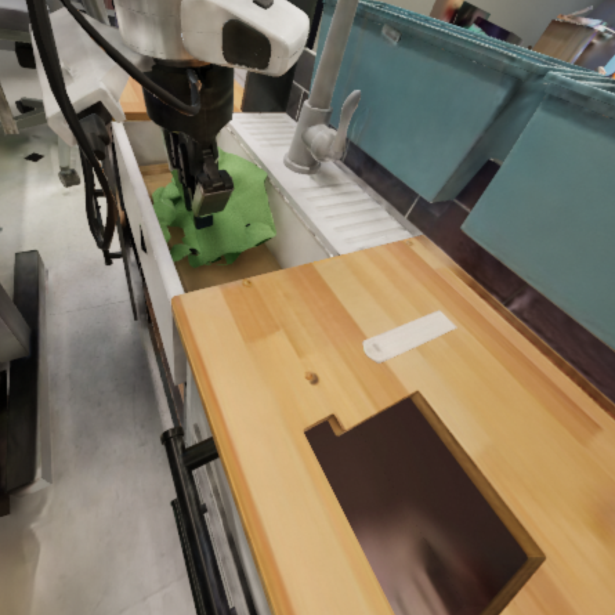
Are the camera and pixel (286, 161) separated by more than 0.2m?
yes

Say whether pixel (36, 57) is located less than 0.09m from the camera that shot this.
no

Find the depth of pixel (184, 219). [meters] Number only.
0.378

